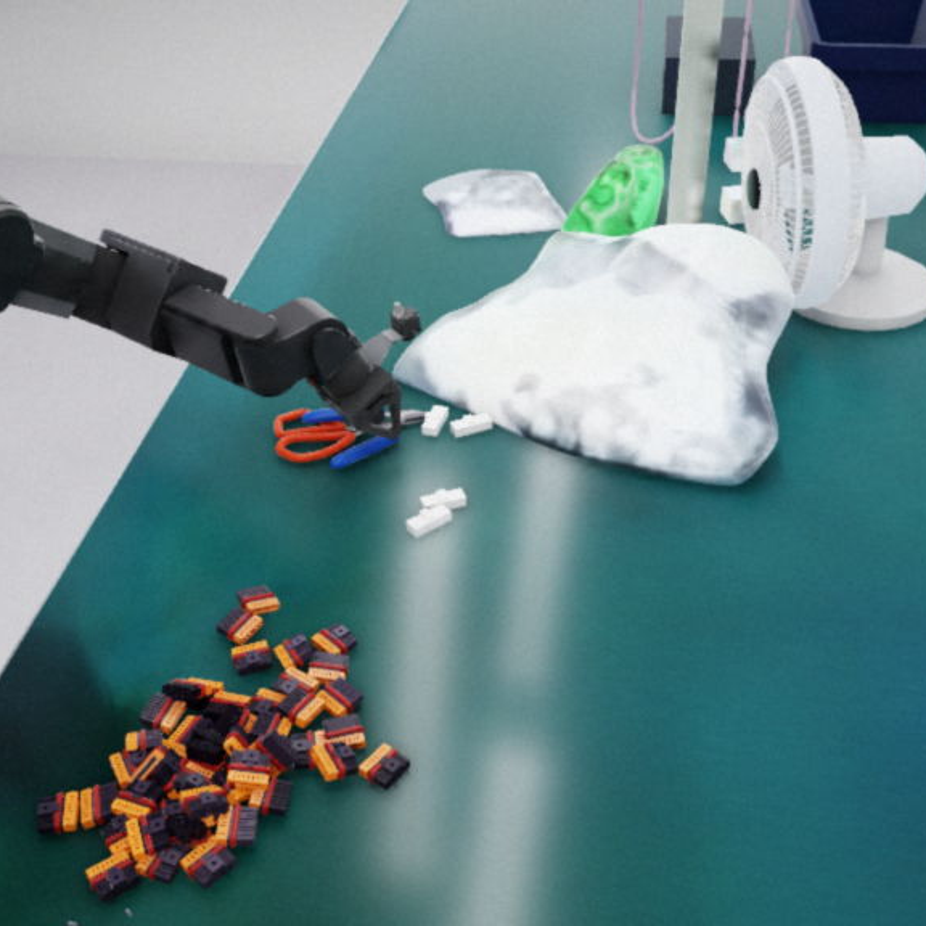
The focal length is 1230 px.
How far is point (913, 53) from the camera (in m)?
2.130
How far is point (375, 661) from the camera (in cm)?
116.9
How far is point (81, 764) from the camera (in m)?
1.077
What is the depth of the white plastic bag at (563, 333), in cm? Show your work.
Physical size ≈ 41.4 cm
Edge pixels: (444, 316), (766, 362)
Apparent size = √((766 - 444)² + (362 - 316)²) = 325 px
Depth = focal length · physical size / apparent size = 1230 · 41.4 / 325 = 156.7 cm
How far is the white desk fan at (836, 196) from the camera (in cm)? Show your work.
Physical size ≈ 33.7 cm
Edge pixels: (826, 66), (847, 327)
Apparent size = √((847 - 826)² + (327 - 66)²) = 262 px
Depth = focal length · physical size / apparent size = 1230 · 33.7 / 262 = 158.2 cm
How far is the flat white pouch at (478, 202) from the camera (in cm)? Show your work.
Physical size ≈ 18.8 cm
Edge pixels: (435, 205), (552, 198)
Apparent size = √((552 - 435)² + (205 - 198)²) = 117 px
Depth = focal length · physical size / apparent size = 1230 · 18.8 / 117 = 197.6 cm
